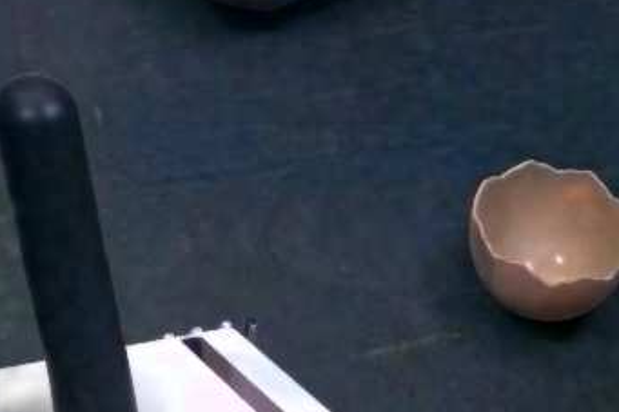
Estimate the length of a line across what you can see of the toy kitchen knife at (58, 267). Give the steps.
Actual span ≈ 1.3 cm
Edge pixels: (25, 274), (108, 258)
Apparent span = sqrt((108 - 25)^2 + (274 - 258)^2) = 85 px
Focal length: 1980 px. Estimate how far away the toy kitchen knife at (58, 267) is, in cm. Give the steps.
Depth = focal length * actual span / apparent span = 1980 * 1.3 / 85 = 30.3 cm
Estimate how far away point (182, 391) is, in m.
0.330
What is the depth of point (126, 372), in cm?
30.6
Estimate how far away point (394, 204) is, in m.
0.546
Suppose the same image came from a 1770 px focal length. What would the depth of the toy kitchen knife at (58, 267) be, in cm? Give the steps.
Depth = focal length * actual span / apparent span = 1770 * 1.3 / 85 = 27.1 cm
